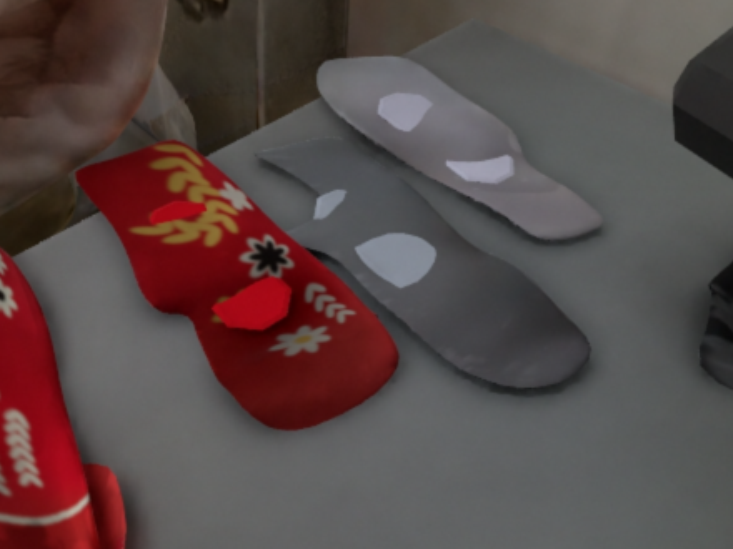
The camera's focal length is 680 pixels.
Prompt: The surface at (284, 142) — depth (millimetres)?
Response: Approximately 321mm.

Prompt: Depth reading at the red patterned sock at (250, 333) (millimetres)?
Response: Around 243mm.

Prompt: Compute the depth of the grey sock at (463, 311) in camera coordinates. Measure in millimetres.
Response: Roughly 250mm.

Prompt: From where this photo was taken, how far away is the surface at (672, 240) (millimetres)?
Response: Roughly 287mm from the viewpoint.

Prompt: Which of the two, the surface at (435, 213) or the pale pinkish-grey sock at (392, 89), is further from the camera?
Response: It's the pale pinkish-grey sock at (392, 89).

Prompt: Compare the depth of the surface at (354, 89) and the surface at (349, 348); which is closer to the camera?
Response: The surface at (349, 348) is closer to the camera.

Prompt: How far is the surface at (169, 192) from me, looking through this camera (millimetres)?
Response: Maybe 289mm.

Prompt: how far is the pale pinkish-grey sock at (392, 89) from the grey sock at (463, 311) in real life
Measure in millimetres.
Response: Straight line: 146mm.

